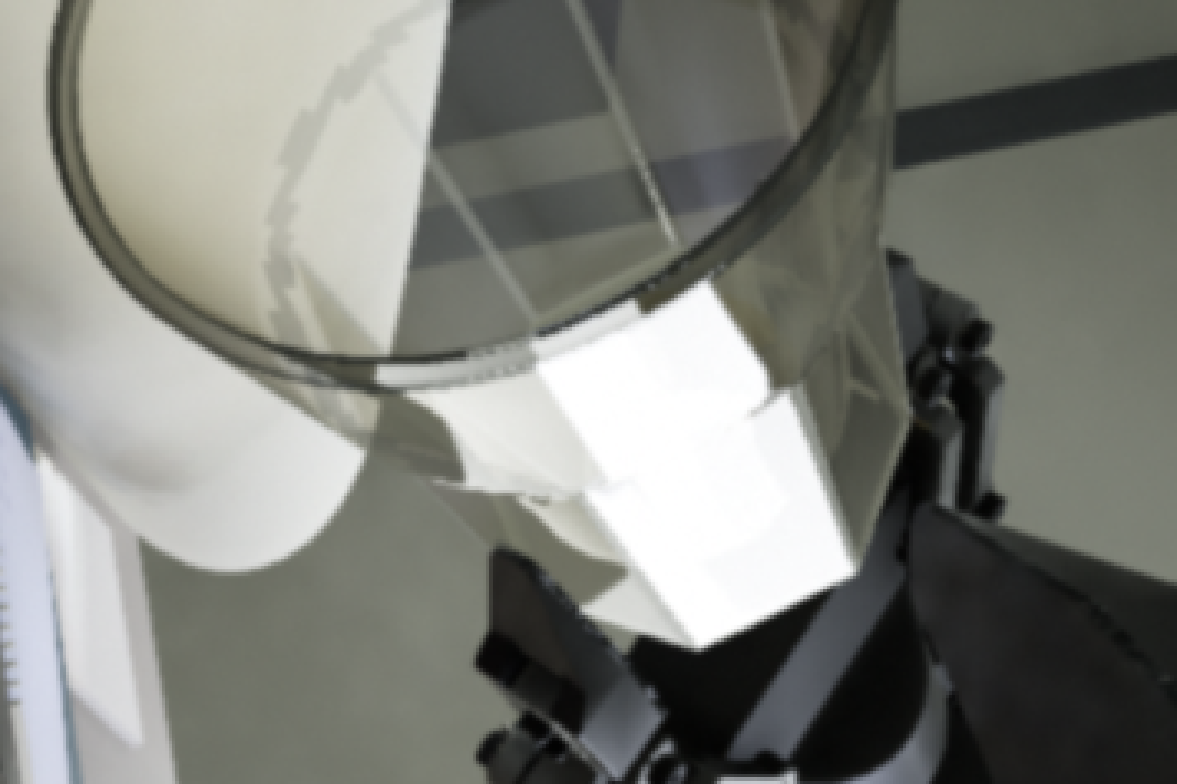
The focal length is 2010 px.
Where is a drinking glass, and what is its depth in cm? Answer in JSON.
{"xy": [550, 176], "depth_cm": 28.1}
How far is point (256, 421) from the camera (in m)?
0.981
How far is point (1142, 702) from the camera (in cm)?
11.2
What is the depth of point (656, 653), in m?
0.348
